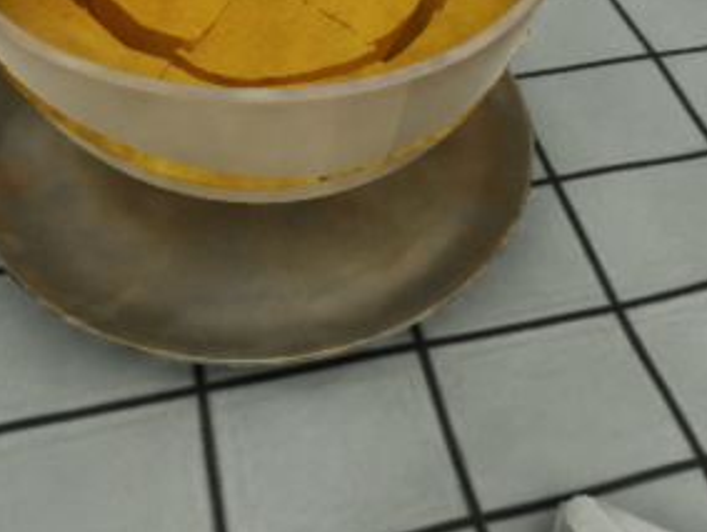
Estimate the true distance between the bowl at column 256, row 148 and the spot at pixel column 468, row 228.
(A) 30.9 centimetres
(B) 12.2 centimetres
(C) 7.6 centimetres
(D) 19.4 centimetres
C

Estimate the true distance between the spot at pixel column 48, row 103 and the spot at pixel column 218, row 156.
(A) 5.0 centimetres
(B) 8.3 centimetres
(C) 3.1 centimetres
(D) 13.6 centimetres
C

Estimate the true distance between the spot at pixel column 178, row 188 and the spot at pixel column 23, row 280.
(A) 2.0 centimetres
(B) 9.4 centimetres
(C) 20.3 centimetres
(D) 4.4 centimetres
D

